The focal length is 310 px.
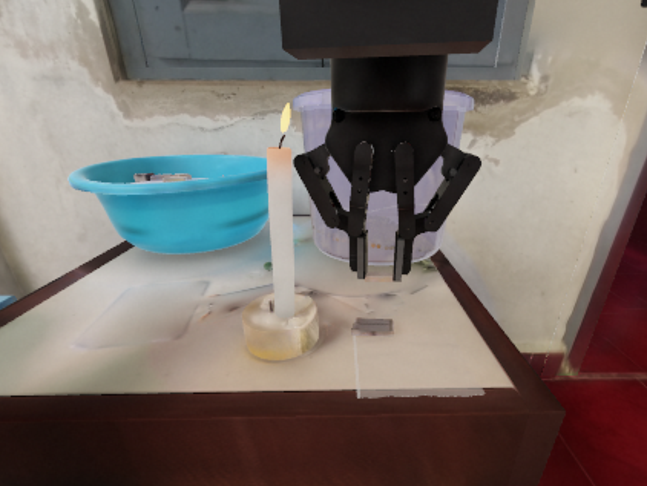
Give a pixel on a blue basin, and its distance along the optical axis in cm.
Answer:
(239, 197), 37.8 cm

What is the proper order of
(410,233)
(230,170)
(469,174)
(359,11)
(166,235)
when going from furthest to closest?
(230,170) → (166,235) → (410,233) → (469,174) → (359,11)

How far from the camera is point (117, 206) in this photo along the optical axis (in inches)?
14.08

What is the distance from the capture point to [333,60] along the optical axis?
0.641 feet

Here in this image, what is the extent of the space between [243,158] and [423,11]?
438 mm

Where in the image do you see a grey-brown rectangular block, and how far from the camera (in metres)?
(357,327), 0.237 metres

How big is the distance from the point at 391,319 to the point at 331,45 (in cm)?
18.9

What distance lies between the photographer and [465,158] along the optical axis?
0.666ft

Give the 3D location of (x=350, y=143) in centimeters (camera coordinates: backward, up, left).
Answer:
(-21.7, 6.8, -2.0)

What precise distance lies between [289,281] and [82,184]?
267 mm

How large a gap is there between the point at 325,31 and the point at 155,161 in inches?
17.65

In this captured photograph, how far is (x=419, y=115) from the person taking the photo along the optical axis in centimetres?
20.0

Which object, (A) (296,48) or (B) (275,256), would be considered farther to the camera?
(B) (275,256)

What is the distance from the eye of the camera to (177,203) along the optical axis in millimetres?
347

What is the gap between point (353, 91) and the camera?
0.609ft

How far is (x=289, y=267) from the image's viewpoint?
0.210m

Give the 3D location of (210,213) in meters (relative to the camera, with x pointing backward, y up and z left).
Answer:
(-0.366, 0.032, 0.126)

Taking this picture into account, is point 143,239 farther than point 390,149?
Yes

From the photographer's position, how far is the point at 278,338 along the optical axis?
8.11 inches

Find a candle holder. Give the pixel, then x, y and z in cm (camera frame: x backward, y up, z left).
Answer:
[275,336], at (-20.5, -6.2, 3.1)
